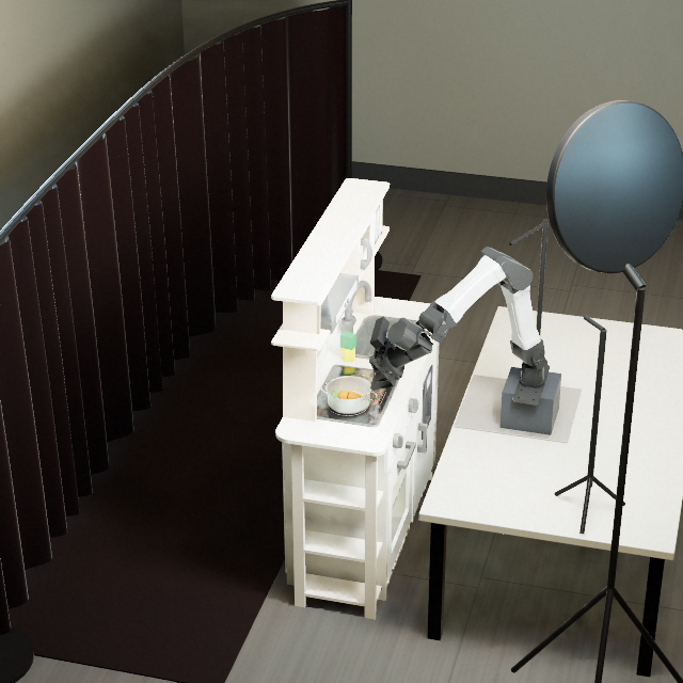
What distance separates the spot at <147, 377> from the camera in cm? Answer: Maybe 526 cm.
The spot at <275, 225> and the spot at <289, 417>: which one is nearer to the camera? Answer: That's the spot at <289, 417>.
In three-dimensional space, how far apart are the metal pot @ <345, 385> and the spot at <173, 669> in cm? Answer: My estimate is 87 cm.
how far away is the spot at <663, 186> from the camera in this shot
(in cm) Answer: I'd say 347 cm.
How much extra distance from the camera does the spot at <134, 539> have compared with the spot at <557, 220> in cm? Answer: Roughly 137 cm.
Give me the depth of the metal pot @ <345, 385>. (in cm) Answer: Roughly 435 cm from the viewpoint.
Estimate the distance between the camera and the spot at <173, 669>. (in cm) Answer: 423 cm.
For the log: distance between the spot at <557, 220> and the spot at <275, 225> in cm? Answer: My estimate is 273 cm.
